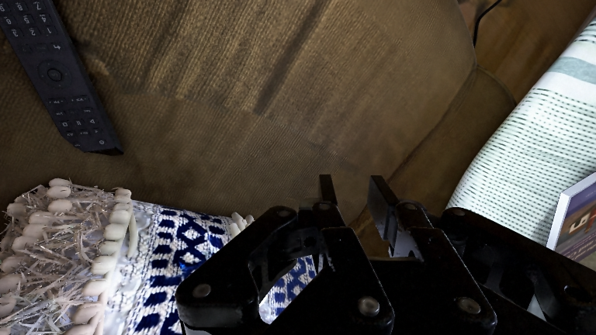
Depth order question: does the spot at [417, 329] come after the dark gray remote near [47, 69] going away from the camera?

Nope.

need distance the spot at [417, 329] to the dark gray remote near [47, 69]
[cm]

34.8 centimetres.

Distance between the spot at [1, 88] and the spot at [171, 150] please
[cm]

15.7 centimetres.

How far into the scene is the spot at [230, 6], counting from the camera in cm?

27.6 centimetres.

